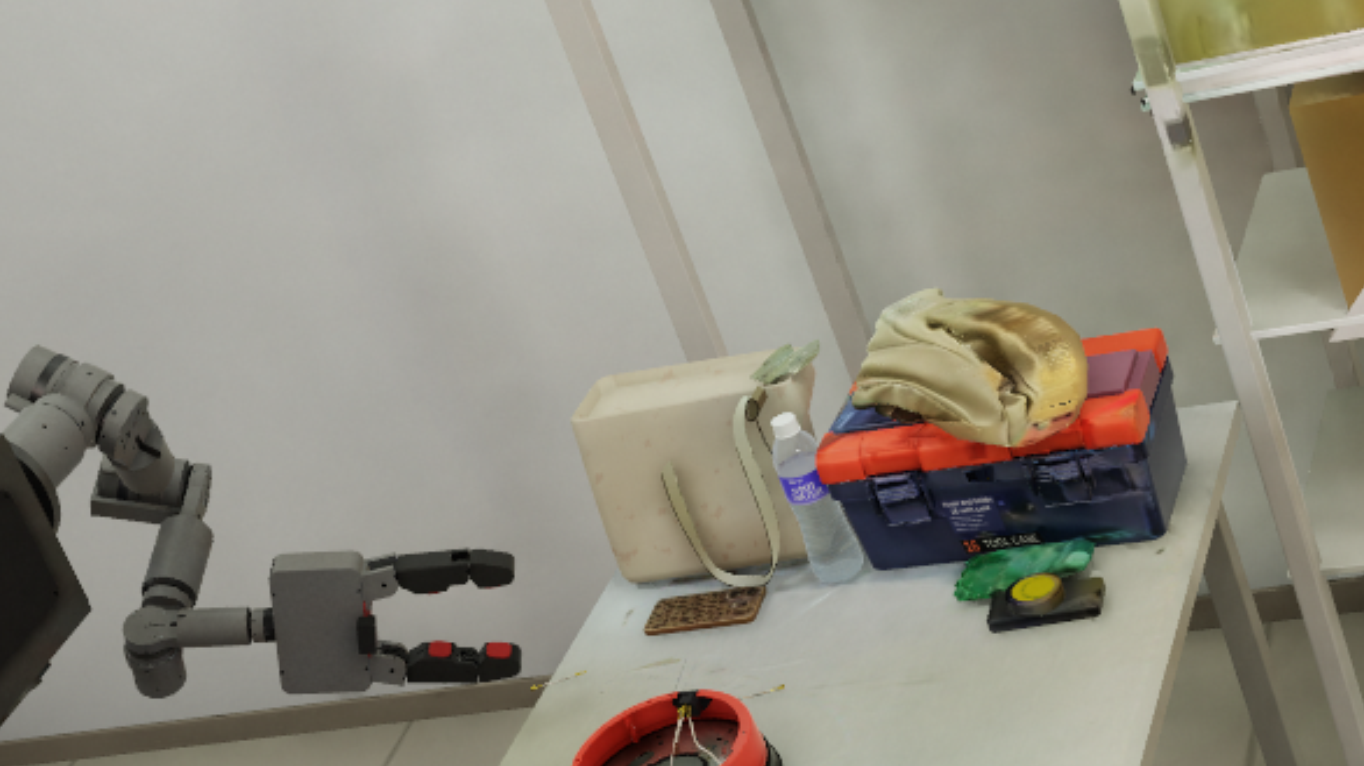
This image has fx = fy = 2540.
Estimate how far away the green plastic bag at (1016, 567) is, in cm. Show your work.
Physical size ≈ 16.3 cm
Edge pixels: (956, 583), (1093, 548)
Apparent size = √((1093 − 956)² + (583 − 548)²) = 141 px
Distance = focal length × physical size ÷ apparent size = 2540 × 16.3 ÷ 141 = 293.6 cm
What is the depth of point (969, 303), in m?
2.980
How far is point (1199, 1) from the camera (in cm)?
303.4
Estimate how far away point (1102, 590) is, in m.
2.874
